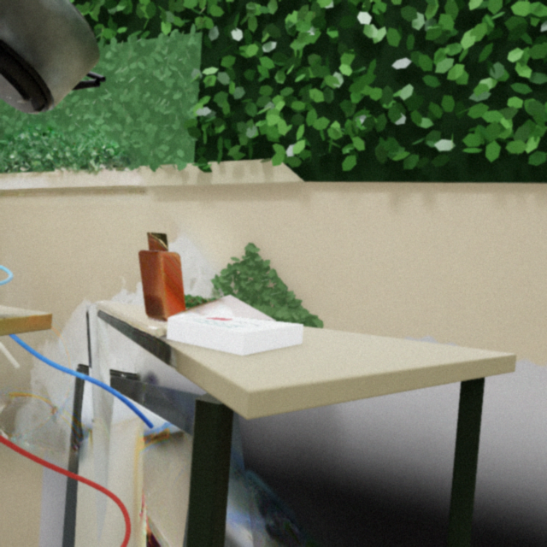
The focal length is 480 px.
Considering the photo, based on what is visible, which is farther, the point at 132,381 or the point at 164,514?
the point at 132,381

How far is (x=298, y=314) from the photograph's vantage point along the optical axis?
0.63 m

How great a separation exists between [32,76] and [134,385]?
0.61m

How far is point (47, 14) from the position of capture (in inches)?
11.43

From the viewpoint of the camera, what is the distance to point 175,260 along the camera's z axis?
0.55 meters

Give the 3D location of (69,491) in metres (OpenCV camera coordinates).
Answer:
(-0.361, 0.385, 0.859)

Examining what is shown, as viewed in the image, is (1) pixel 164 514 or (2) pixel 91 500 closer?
(1) pixel 164 514

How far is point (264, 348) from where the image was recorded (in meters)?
0.42

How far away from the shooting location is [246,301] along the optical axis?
715mm

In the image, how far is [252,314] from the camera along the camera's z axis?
50.1cm

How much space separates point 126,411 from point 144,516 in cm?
14.1

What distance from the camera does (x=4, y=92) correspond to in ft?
1.04

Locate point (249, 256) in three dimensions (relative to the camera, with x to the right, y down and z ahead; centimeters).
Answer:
(-3.6, -2.5, 71.7)

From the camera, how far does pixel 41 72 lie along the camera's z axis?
0.993ft

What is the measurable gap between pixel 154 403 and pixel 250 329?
44.8 cm

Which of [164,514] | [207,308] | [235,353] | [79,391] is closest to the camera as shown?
[235,353]

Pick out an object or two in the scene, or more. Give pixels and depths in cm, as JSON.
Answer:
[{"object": "white printed box", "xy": [235, 332], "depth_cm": 40.5}, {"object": "brown bottle", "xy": [166, 280], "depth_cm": 54.1}]

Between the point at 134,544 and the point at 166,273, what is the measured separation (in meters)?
0.41
